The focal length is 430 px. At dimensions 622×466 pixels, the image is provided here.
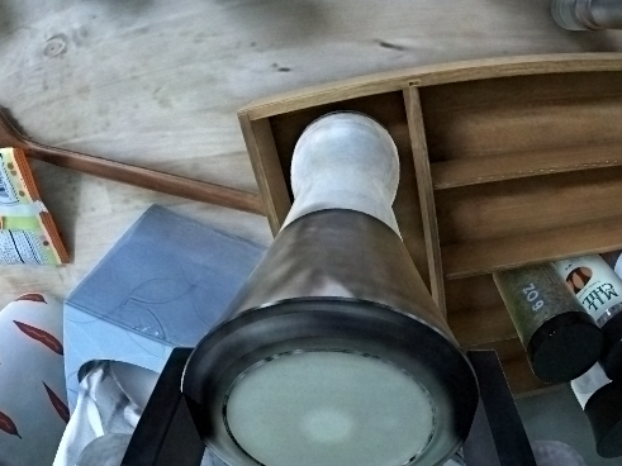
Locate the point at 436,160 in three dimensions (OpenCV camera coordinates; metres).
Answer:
(0.083, -0.050, 0.277)

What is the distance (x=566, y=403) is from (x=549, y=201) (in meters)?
0.197

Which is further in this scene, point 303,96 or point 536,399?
point 536,399

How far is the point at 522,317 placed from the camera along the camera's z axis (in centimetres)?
24.1

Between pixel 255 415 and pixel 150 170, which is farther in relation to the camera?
pixel 150 170

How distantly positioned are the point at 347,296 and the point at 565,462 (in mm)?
52

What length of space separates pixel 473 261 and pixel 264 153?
0.507 feet

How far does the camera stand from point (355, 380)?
77 millimetres

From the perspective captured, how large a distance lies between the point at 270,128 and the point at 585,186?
0.758 feet

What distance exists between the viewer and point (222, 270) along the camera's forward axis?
0.276 metres

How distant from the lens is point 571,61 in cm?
19.9

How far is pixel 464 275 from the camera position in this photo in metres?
0.269

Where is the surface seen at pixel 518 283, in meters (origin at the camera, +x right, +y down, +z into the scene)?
(0.137, 0.032, 0.260)

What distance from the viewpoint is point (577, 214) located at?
11.09 inches

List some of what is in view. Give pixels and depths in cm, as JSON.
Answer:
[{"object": "food packet", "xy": [0, 182], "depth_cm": 27.6}]

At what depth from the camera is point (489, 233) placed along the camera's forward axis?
296 mm

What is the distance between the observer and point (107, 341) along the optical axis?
21.0cm

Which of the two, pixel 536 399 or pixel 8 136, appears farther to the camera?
pixel 536 399
